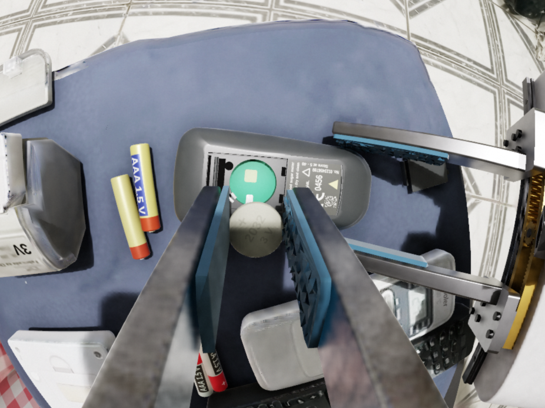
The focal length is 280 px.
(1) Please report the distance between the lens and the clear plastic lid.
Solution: 122 mm or so.
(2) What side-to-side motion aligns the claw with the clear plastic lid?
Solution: Estimate: 159 mm to the left.
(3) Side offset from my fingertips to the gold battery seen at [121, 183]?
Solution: Around 65 mm to the left.
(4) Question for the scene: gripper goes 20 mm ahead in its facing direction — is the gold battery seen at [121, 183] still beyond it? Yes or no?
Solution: Yes.
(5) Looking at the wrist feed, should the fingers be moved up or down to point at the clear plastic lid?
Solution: In the picture, up.
